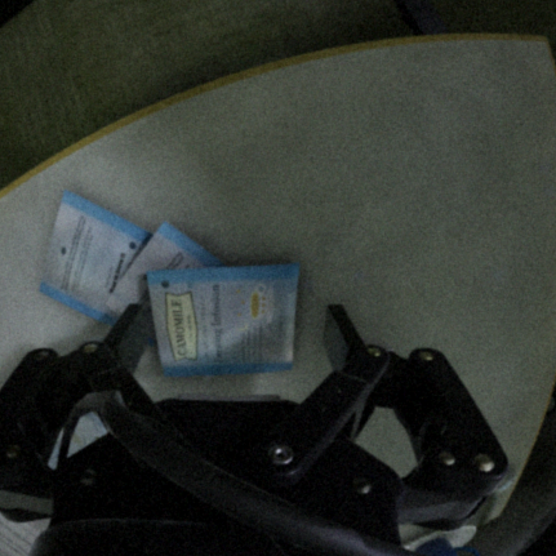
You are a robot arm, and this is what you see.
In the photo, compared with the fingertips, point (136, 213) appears higher.
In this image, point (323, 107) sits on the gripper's right.
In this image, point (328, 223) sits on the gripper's right.
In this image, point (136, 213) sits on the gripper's left.
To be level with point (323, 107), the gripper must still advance 0.8 cm.
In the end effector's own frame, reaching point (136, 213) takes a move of 5.0 cm left, 4.9 cm up and 1.1 cm forward.
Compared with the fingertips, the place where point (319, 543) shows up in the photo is lower.
